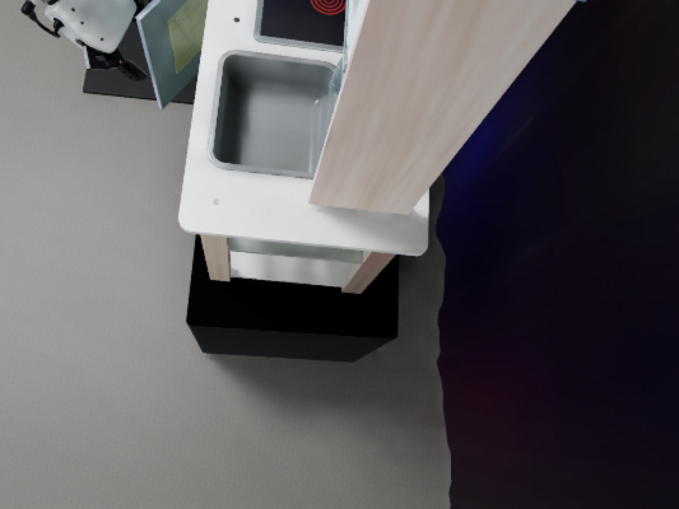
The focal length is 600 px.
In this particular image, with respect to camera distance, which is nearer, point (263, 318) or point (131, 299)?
point (263, 318)

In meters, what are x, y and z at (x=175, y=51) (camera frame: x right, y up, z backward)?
(-0.269, 0.333, -0.981)

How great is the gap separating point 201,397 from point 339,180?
919 mm

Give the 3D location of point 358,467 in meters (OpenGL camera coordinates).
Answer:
(0.044, -0.496, -1.404)

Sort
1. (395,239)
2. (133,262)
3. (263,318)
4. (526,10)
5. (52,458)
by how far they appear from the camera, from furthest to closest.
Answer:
(133,262) → (52,458) → (263,318) → (395,239) → (526,10)

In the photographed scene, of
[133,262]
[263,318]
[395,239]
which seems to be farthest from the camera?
[133,262]

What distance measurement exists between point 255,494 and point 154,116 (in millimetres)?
971

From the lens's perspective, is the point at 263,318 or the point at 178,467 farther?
the point at 178,467

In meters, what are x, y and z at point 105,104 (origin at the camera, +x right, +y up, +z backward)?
(-0.609, 0.389, -1.550)

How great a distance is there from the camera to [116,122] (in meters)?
1.542

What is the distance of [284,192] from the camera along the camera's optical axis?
706 mm

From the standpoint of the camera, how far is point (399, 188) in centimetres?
64.8

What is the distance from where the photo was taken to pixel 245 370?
1423 millimetres

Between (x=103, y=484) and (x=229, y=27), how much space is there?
3.406ft

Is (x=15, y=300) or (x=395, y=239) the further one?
(x=15, y=300)

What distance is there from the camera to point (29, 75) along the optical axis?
154.0 cm

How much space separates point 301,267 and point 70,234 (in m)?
0.718

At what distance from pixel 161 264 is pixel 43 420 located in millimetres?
434

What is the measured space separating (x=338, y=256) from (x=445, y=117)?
15.99 inches

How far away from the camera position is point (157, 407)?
1370 millimetres

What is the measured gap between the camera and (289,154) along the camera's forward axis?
78.0 centimetres

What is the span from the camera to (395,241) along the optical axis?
71.1 centimetres

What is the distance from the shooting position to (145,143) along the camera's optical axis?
153.9cm
